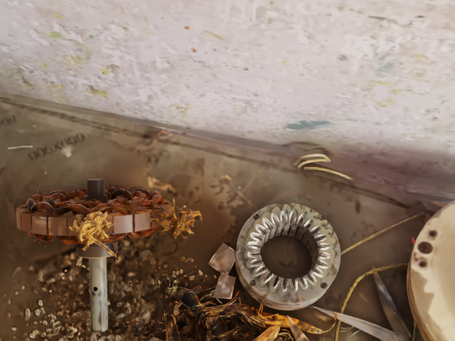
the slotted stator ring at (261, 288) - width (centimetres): 9.3
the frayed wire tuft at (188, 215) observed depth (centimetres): 45.0
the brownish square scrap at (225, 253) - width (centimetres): 2.1
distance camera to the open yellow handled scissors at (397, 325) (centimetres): 50.9
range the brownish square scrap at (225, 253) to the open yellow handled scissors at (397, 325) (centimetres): 16.6
